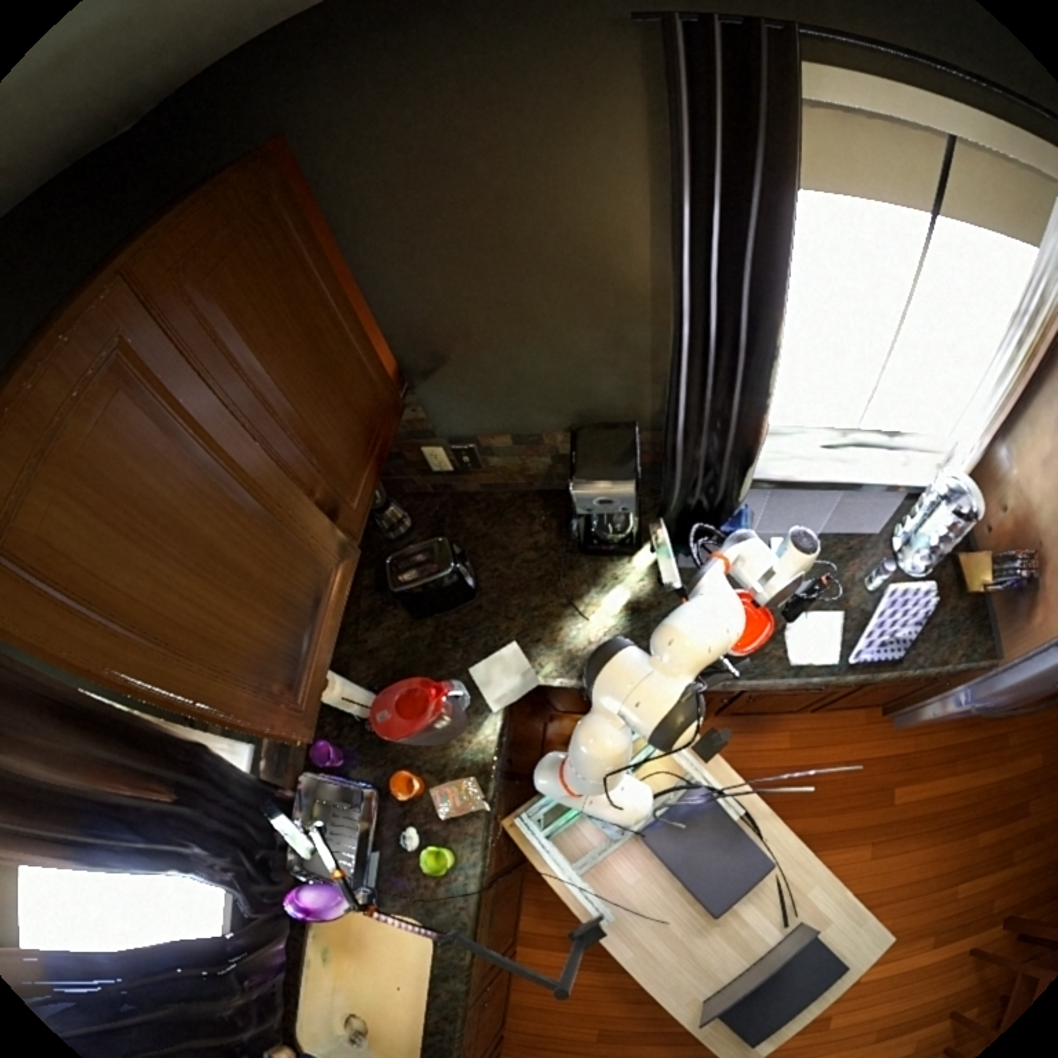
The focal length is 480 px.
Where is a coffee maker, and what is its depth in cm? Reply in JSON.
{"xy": [590, 474], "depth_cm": 118.7}
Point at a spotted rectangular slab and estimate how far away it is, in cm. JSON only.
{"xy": [897, 606], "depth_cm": 113.0}
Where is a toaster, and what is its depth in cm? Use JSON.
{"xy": [416, 572], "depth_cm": 138.6}
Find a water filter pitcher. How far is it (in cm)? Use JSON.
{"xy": [456, 715], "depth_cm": 115.0}
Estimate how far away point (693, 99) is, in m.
0.503
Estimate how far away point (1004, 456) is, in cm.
96.6
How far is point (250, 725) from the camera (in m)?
0.650
